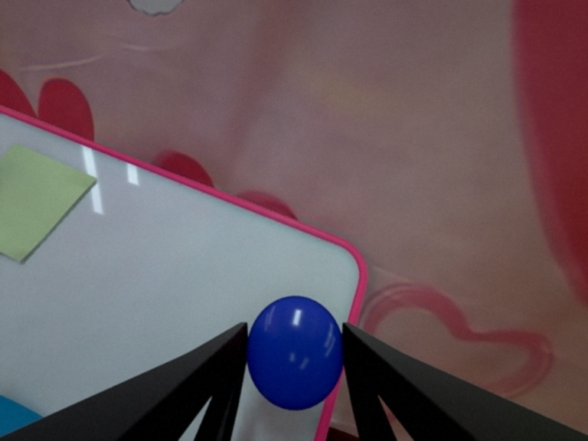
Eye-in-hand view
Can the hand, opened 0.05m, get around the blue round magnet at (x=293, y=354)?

Yes.

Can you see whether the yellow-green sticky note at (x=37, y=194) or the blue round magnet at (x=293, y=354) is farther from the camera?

The yellow-green sticky note.

